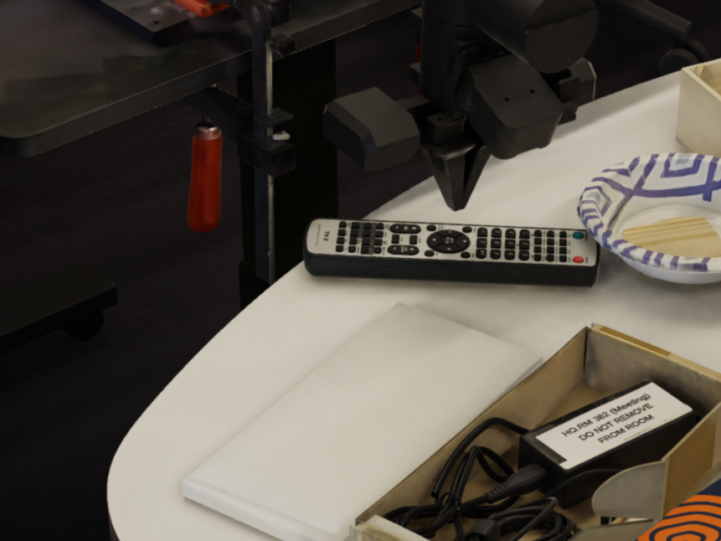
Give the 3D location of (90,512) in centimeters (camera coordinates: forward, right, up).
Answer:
(273.6, -29.2, -26.1)

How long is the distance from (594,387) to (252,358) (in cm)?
22.7

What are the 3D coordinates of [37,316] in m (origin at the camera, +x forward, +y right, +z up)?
(2.904, -0.370, -0.053)

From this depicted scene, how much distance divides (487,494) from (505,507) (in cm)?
1.9

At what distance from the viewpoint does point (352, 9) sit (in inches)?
70.25

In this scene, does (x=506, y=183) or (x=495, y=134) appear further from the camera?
(x=506, y=183)

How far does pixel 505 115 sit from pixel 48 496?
1.271 metres

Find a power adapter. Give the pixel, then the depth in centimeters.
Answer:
(615, 438), 155.3 centimeters

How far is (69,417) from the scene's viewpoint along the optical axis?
2.879m

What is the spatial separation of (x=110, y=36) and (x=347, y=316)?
25.6 cm

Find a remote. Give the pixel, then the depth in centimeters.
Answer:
(484, 243), 175.6 centimeters

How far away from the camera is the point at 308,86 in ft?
6.298

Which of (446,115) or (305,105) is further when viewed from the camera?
(305,105)

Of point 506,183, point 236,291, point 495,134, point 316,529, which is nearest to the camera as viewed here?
point 316,529

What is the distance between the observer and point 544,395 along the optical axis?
1.611 m

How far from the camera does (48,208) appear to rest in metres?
3.255

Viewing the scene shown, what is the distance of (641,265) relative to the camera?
174.4 cm

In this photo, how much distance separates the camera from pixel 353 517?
1520 millimetres

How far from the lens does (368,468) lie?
1560 mm
